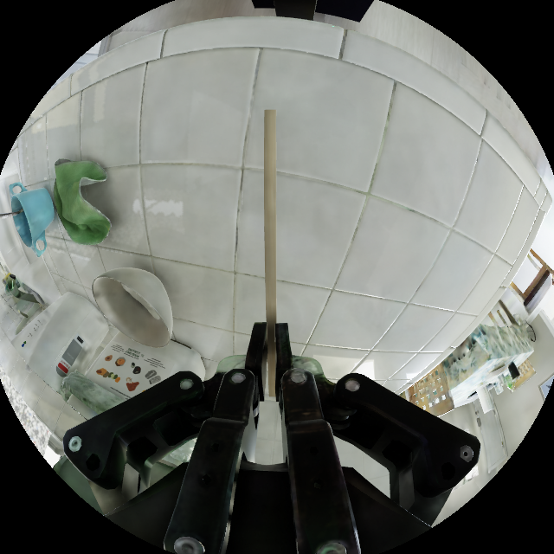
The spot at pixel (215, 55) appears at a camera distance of 89 mm.
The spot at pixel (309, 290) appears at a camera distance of 228 mm.
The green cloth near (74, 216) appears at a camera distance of 145 mm.
